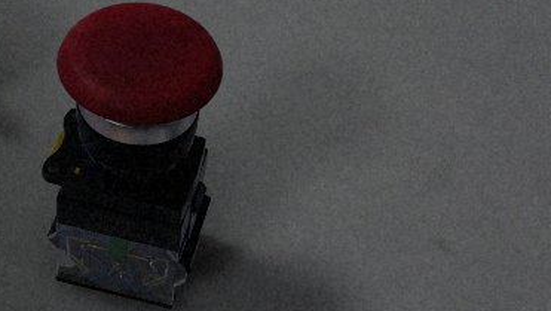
need width of the red button seen at (143, 136)
3.9 cm

Where along the depth axis is the red button seen at (143, 136), counting from the camera?
31.8 cm

